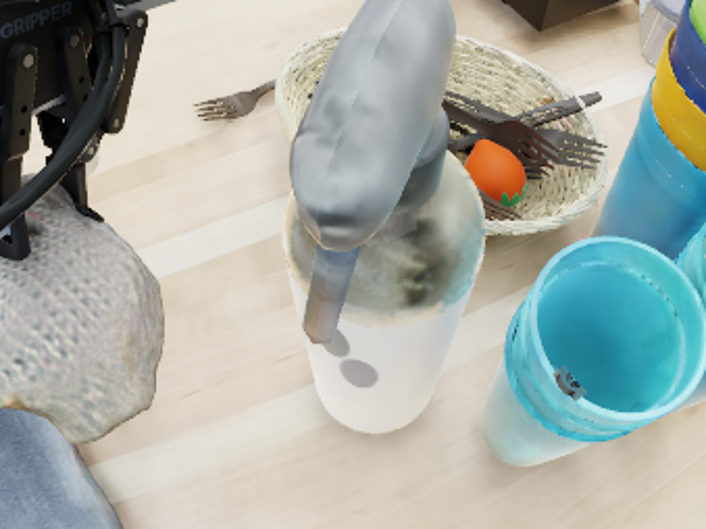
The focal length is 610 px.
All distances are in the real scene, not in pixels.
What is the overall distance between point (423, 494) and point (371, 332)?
0.574ft

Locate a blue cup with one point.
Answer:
(598, 290)

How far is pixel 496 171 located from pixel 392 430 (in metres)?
0.171

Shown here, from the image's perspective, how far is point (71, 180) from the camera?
255 mm

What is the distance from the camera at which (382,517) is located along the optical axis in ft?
1.062

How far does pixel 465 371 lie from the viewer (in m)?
0.365

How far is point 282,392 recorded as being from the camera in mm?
358

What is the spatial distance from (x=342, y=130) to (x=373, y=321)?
0.302 ft

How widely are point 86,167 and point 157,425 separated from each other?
0.541 ft

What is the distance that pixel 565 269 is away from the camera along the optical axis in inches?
9.52

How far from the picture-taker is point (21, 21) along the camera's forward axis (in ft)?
0.601

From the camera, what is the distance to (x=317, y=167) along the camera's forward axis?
10.9cm

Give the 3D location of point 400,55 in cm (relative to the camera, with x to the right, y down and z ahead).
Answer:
(1.0, -4.2, 11.7)

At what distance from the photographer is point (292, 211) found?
0.193 meters

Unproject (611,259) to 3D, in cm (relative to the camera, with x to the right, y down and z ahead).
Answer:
(10.8, 0.0, 24.1)

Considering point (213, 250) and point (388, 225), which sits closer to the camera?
point (388, 225)

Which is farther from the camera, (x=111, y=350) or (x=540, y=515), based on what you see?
(x=540, y=515)
